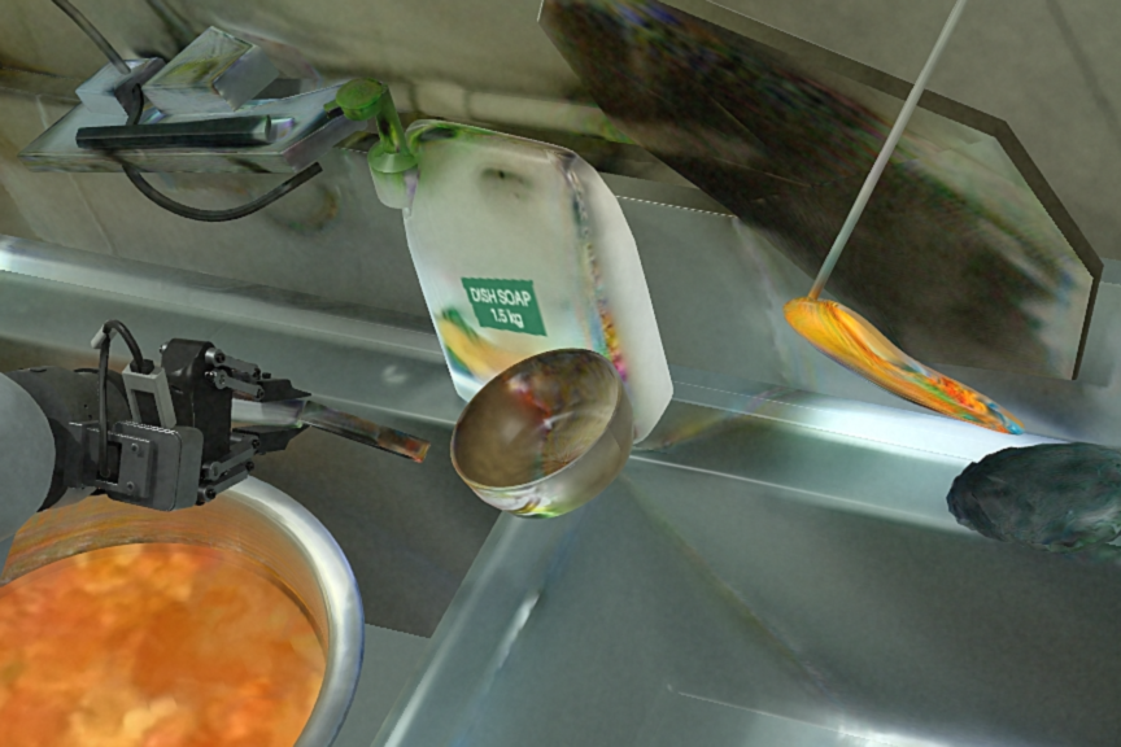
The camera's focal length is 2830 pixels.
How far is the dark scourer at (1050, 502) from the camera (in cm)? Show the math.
Physical size ≈ 7.3 cm
Opposite edges: (1044, 552), (1059, 443)
Size in pixels = √((1059 - 1044)² + (552 - 443)²) = 110 px
Depth = focal length · physical size / size in pixels = 2830 · 7.3 / 110 = 187.8 cm
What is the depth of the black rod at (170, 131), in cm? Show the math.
Physical size ≈ 13.5 cm
Opposite edges: (75, 136), (271, 127)
Size in pixels = √((271 - 75)² + (136 - 127)²) = 196 px
Depth = focal length · physical size / size in pixels = 2830 · 13.5 / 196 = 194.9 cm
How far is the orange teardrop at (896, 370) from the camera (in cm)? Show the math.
Physical size ≈ 13.6 cm
Opposite edges: (788, 301), (988, 429)
Size in pixels = √((988 - 788)² + (429 - 301)²) = 237 px
Depth = focal length · physical size / size in pixels = 2830 · 13.6 / 237 = 162.4 cm
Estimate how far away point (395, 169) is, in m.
1.79
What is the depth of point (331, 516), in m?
2.05
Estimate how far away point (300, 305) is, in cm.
202.2
